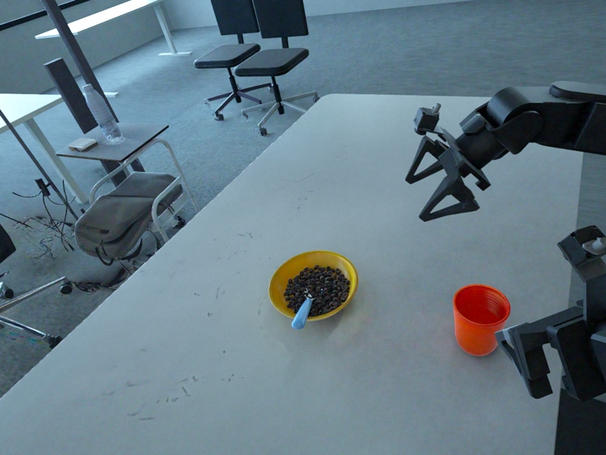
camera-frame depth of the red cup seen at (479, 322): 578 mm
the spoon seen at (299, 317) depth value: 587 mm
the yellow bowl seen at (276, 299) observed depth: 656 mm
